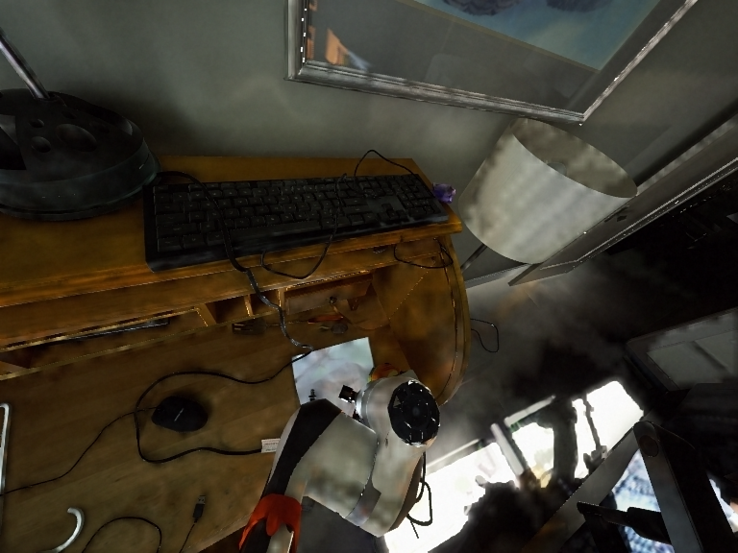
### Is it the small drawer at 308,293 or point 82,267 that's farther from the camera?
the small drawer at 308,293

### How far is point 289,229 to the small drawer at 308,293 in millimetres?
~215mm

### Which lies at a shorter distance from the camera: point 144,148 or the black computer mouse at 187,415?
point 144,148

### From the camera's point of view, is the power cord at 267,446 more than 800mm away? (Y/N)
N

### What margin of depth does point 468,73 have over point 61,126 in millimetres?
~237mm

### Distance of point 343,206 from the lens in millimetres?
~386mm

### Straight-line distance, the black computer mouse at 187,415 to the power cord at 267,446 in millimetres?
~184mm

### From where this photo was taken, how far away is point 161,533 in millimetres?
~434mm

